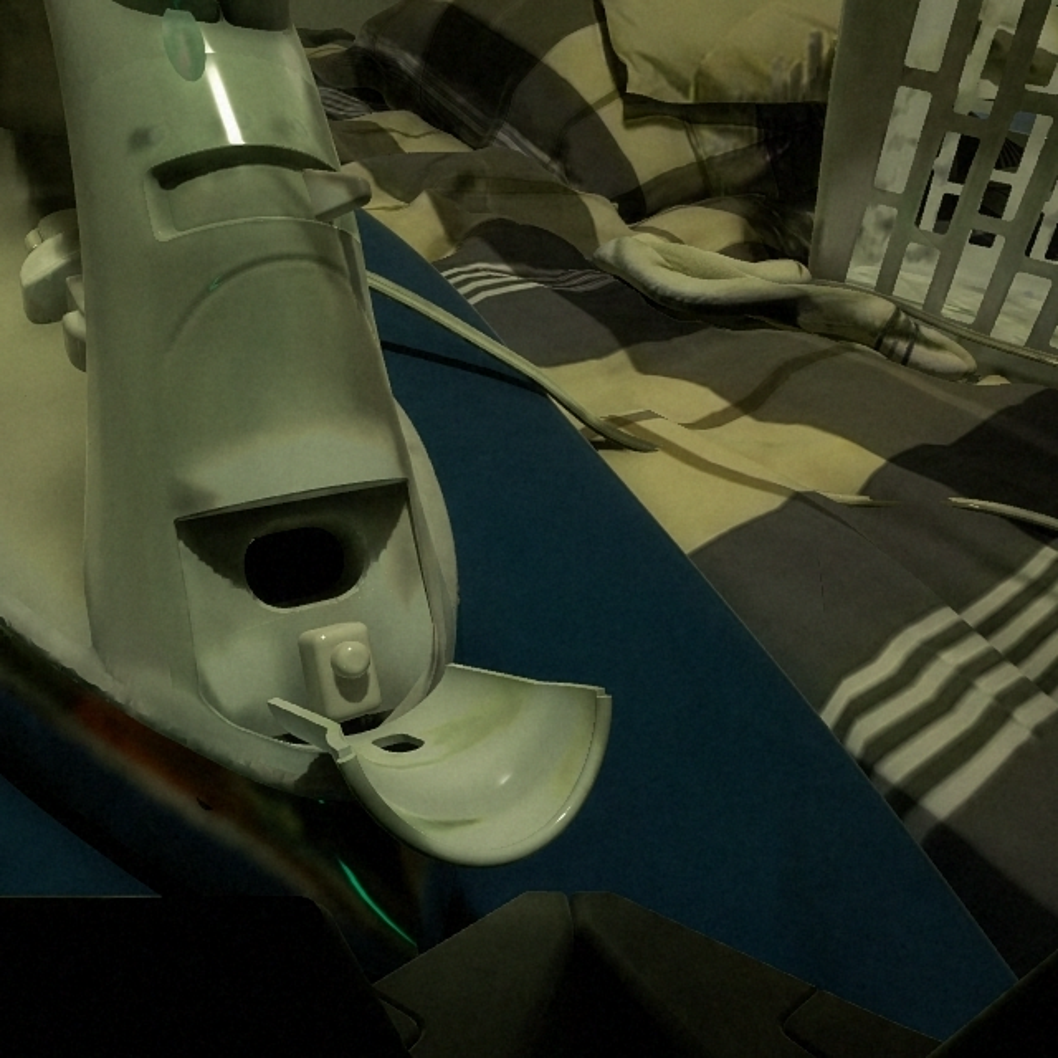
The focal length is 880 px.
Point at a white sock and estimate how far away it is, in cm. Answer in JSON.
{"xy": [862, 314], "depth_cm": 45.3}
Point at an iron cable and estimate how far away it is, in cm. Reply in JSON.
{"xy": [498, 352], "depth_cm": 30.7}
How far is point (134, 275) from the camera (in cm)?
11.4
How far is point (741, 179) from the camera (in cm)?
79.6
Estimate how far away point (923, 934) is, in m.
0.145
